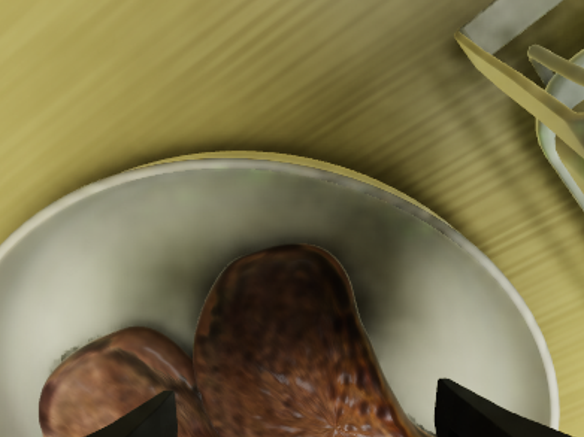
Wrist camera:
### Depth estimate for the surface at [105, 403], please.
21.9 centimetres

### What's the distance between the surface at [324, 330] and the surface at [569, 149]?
11.2 centimetres

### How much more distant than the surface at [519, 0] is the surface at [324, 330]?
3.5 centimetres

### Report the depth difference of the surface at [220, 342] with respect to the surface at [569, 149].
9.3 centimetres

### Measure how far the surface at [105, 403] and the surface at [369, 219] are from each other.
12.2 centimetres

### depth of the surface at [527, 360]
19.3 centimetres

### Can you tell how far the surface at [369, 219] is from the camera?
19.4 centimetres

